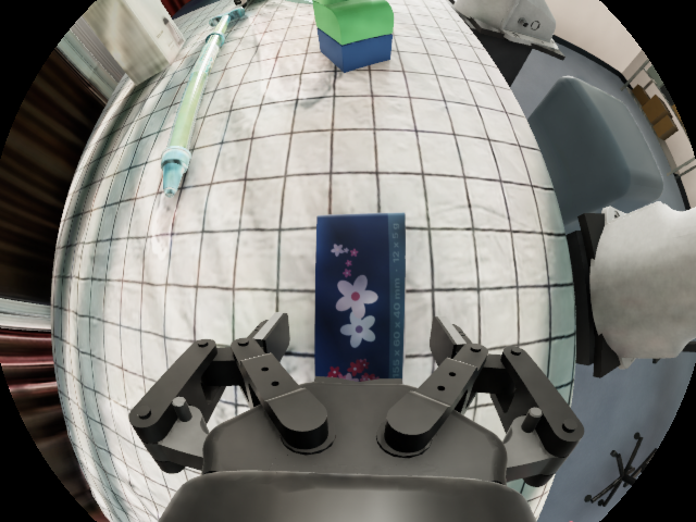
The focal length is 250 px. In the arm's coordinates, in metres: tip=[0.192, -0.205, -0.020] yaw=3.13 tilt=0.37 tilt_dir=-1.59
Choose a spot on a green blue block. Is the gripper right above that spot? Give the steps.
Green blue block: pixel (370, 54)
Where the gripper would land: (360, 324)
Offset right in the image ≈ 0.009 m
Offset up in the image ≈ 0.270 m
Image right, in the arm's axes = (cos(yaw), sin(yaw)) = (cos(3.13), sin(3.13)) = (-1.000, 0.012)
Image up, in the arm's axes = (-sin(yaw), cos(yaw)) = (-0.012, -1.000)
Move = offset right · image right + offset up · image up = 0.009 · (-1.000, 0.012) + 0.270 · (-0.012, -1.000) = (-0.012, -0.270) m
New position = tip + move = (0.192, -0.205) + (-0.012, -0.270) = (0.180, -0.475) m
Length of the move = √((-0.012)² + (-0.270)²) = 0.270 m
Lined up (within 0.02 m)? 0.270 ≥ 0.02, so no
